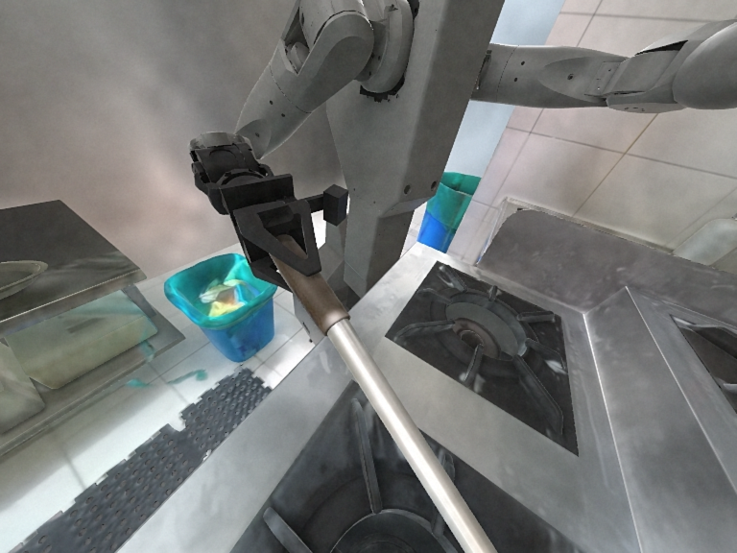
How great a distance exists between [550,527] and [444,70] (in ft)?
2.38

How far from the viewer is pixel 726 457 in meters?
0.22

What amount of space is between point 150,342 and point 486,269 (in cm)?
130.0

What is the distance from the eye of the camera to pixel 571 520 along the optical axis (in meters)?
0.24

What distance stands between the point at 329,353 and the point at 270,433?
0.398 feet

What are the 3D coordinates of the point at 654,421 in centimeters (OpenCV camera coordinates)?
(37.1, 18.8, 28.4)

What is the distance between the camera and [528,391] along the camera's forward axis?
1.149 feet

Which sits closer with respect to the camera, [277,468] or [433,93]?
[277,468]

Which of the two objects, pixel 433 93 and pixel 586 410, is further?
pixel 433 93

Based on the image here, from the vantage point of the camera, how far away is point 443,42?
0.41 meters

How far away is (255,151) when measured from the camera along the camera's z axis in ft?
1.97

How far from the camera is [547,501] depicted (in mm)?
253

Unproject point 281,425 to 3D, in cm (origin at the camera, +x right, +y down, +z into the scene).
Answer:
(-10.6, 18.3, 26.9)

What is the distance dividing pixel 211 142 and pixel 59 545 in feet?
3.94

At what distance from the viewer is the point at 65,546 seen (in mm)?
619

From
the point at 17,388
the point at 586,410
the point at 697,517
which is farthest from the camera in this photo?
the point at 17,388

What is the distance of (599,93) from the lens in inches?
19.05
